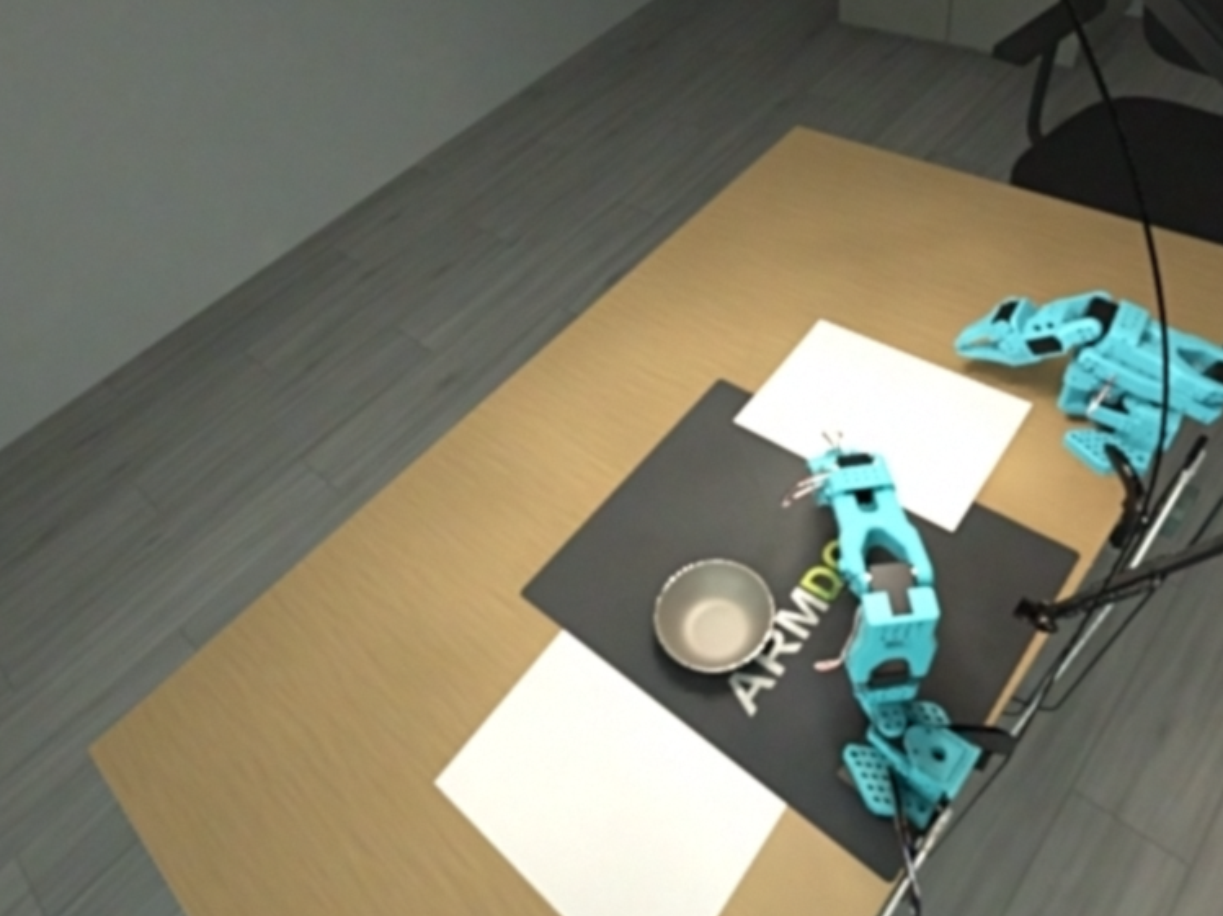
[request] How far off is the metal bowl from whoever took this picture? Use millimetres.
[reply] 837 mm
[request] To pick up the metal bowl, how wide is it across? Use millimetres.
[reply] 121 mm
